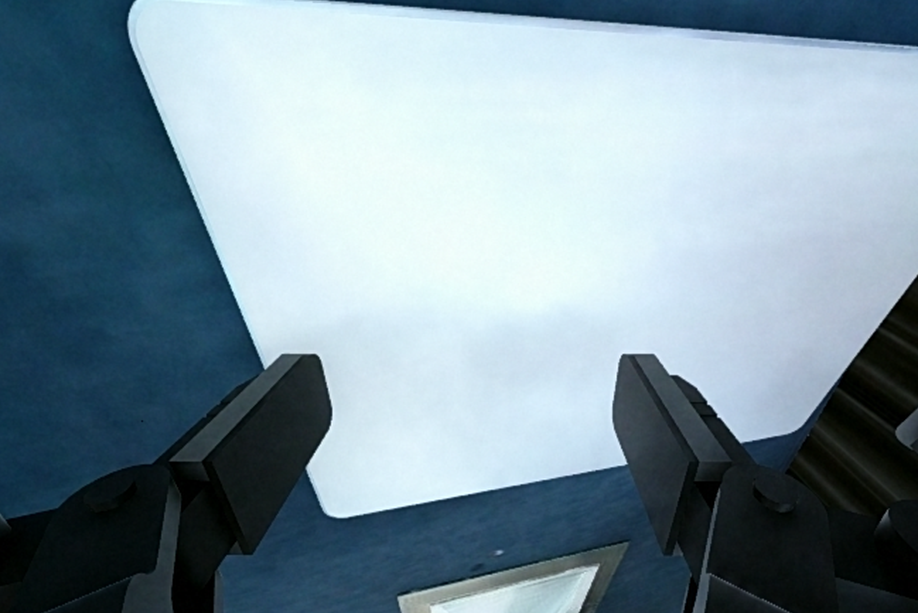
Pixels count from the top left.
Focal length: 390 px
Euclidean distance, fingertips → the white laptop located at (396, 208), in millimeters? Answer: Approximately 56 millimeters.
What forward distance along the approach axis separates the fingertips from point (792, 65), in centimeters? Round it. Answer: Approximately 6 centimeters.
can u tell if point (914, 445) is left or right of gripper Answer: Right.
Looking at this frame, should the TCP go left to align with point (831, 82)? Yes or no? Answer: No.
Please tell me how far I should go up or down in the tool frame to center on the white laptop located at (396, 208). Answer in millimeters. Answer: Up: 37 millimeters.
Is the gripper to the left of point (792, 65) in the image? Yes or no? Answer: Yes.
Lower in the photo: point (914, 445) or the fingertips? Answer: Point (914, 445).
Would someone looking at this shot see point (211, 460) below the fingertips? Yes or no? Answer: Yes.
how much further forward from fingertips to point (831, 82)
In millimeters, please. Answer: Approximately 61 millimeters.
